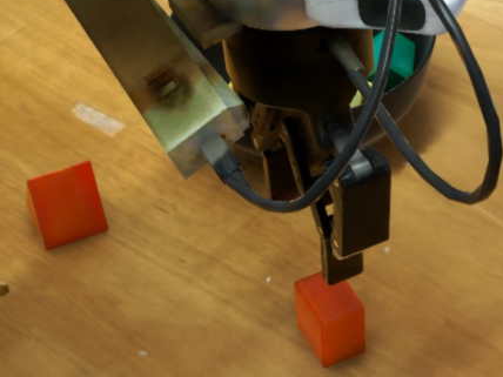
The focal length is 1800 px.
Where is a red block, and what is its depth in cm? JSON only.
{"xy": [328, 305], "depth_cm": 99.7}
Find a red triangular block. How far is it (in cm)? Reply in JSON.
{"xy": [68, 217], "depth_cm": 109.4}
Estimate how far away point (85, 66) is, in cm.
122.3
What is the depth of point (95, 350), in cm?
103.4
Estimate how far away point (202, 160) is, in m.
0.804
